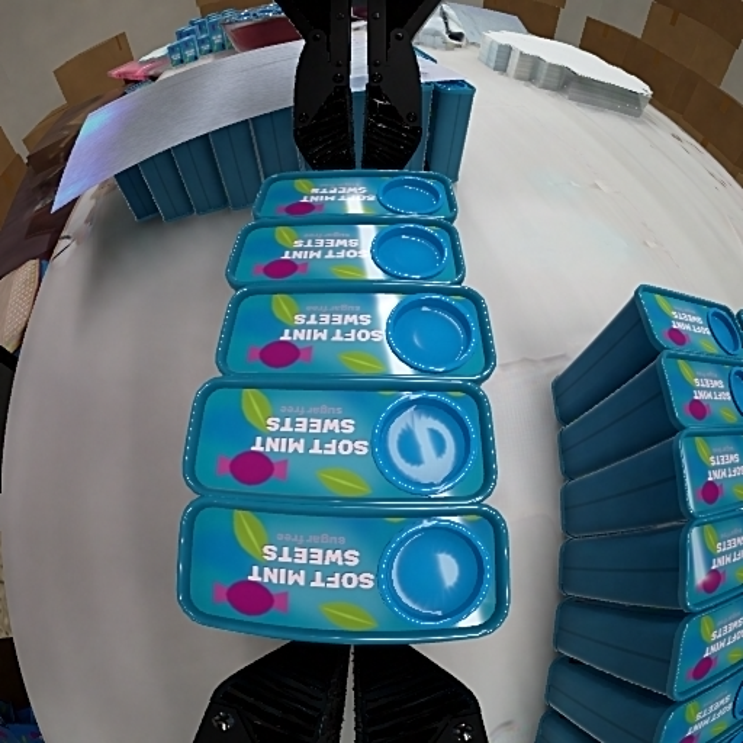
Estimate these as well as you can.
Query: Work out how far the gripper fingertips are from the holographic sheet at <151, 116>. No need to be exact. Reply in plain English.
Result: My estimate: 37 cm.
